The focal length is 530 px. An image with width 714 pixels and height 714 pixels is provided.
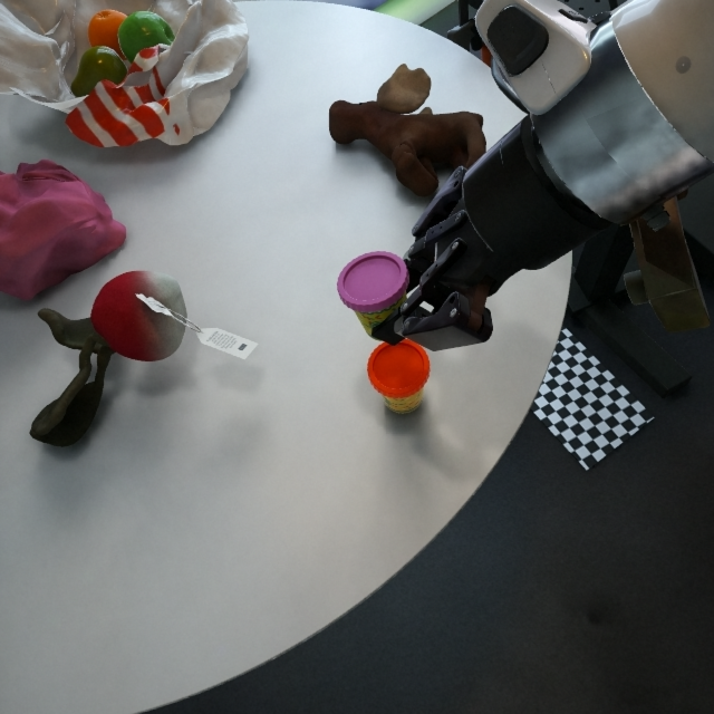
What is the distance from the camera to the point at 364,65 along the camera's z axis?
0.742m

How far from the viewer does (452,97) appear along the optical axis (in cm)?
67.8

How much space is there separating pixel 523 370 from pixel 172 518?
0.329m

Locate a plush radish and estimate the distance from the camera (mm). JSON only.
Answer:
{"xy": [123, 326], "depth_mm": 449}

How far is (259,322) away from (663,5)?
0.411 meters

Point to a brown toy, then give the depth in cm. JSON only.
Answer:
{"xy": [411, 142], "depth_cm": 55.6}

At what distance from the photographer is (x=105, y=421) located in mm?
507

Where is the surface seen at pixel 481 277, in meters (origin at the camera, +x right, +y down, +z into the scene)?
(0.072, -0.046, 0.308)

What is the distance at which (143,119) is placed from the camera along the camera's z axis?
66.0 cm

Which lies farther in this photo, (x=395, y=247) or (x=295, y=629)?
(x=395, y=247)

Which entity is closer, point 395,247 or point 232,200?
point 395,247

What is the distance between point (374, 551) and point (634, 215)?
29.4 cm

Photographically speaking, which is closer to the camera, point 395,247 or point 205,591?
point 205,591

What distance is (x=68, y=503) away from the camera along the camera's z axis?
1.539ft

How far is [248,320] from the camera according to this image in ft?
1.784

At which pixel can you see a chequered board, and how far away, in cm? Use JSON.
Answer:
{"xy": [580, 391], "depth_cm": 126.3}

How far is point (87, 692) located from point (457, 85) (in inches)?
29.36

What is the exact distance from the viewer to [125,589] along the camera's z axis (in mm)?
424

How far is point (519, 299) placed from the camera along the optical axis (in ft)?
1.671

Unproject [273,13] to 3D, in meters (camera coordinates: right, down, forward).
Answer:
(-0.133, -0.548, 0.850)
